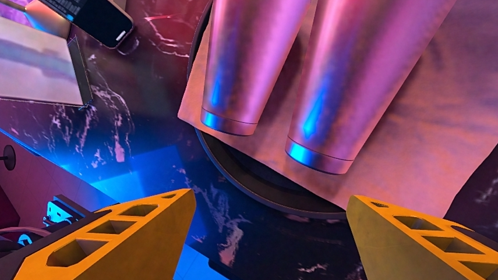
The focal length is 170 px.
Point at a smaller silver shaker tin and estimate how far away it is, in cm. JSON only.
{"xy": [261, 13], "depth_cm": 13.0}
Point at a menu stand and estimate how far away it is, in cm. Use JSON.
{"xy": [2, 59], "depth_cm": 26.8}
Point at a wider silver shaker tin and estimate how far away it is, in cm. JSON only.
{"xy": [374, 6], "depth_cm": 9.8}
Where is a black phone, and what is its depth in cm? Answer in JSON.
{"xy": [76, 0], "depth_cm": 25.0}
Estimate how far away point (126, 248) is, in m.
0.05
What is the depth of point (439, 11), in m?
0.10
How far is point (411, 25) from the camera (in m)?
0.10
